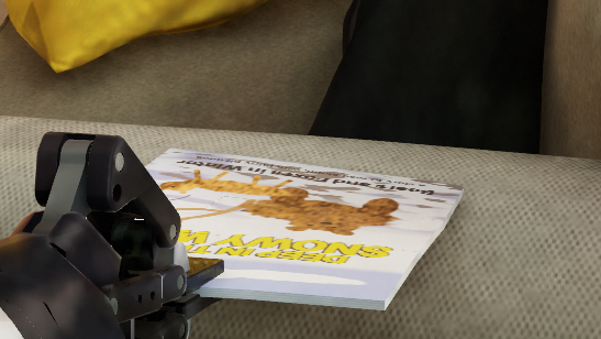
[request] Depth of the book at <258, 232> from the viewer? Report lengths in inches. Format: JSON
[reply] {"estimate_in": 24.0}
[request] how much further back is pixel <279, 58> compared to pixel <538, 145>
Report lengths in inches. Format: JSON
[reply] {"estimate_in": 8.7}
[request] In this image, which is closer: pixel <600, 232> or pixel <30, 227>? Format: JSON
[reply] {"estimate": "pixel <30, 227>"}
[request] Distance from camera: which is greater, pixel <441, 265> or pixel <185, 59>? Format: JSON
[reply] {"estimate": "pixel <185, 59>"}
[request] Pixel <45, 97>: more than 20 in from the lens or not? Format: JSON
[reply] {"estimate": true}
[request] In the actual world, the book at <258, 232> is how far from pixel <45, 97>? Report lengths in inches. Format: JSON
[reply] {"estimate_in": 27.5}
